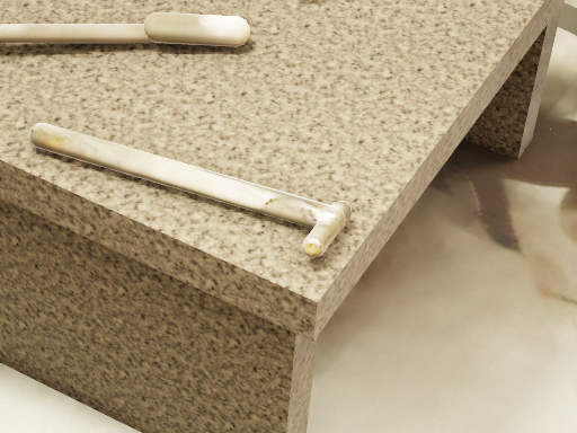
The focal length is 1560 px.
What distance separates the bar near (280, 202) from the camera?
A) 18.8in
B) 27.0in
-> B) 27.0in
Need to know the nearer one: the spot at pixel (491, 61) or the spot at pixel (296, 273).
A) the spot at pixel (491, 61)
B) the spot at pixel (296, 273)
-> B) the spot at pixel (296, 273)
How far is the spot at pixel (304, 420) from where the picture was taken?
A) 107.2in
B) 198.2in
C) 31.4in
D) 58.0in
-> C) 31.4in
